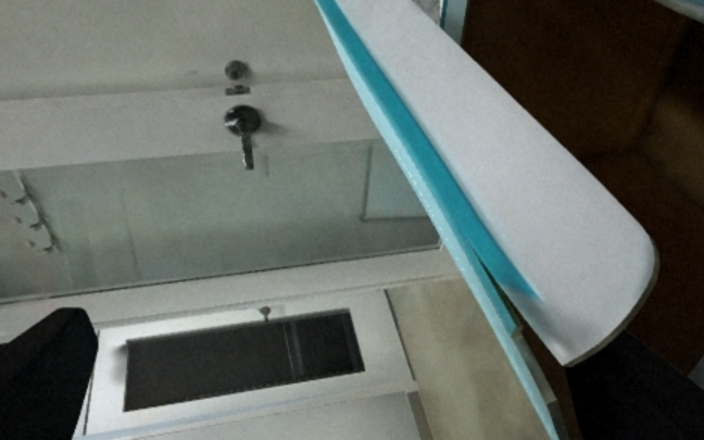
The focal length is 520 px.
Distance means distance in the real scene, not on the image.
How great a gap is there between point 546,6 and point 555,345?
26.2 cm

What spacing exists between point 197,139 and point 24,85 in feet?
1.582

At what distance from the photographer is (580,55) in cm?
30.6

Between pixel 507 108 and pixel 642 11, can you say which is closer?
pixel 507 108

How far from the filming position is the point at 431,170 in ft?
0.346

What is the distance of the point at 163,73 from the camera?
4.646ft

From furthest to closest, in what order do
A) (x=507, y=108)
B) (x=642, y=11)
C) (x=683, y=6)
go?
(x=642, y=11)
(x=683, y=6)
(x=507, y=108)

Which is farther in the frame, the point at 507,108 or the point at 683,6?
the point at 683,6

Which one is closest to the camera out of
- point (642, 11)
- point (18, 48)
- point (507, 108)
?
point (507, 108)

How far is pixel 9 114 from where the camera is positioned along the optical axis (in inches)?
45.52

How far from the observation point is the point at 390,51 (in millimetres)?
138

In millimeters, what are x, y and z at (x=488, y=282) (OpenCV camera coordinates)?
(22, 10, 82)

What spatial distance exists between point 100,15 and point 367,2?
135.6 cm

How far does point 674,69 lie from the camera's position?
0.325 m

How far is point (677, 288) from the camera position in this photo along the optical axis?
26.1cm

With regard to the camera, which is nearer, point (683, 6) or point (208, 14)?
point (683, 6)

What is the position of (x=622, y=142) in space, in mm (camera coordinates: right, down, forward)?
(184, -52, 357)

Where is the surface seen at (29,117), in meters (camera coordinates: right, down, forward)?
(-0.724, -0.229, 1.172)

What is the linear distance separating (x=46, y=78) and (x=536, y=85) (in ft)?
4.617

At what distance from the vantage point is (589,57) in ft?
1.012

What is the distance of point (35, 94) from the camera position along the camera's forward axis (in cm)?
137.8

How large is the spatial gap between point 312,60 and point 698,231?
1.309 metres

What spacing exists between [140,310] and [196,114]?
35.63 inches
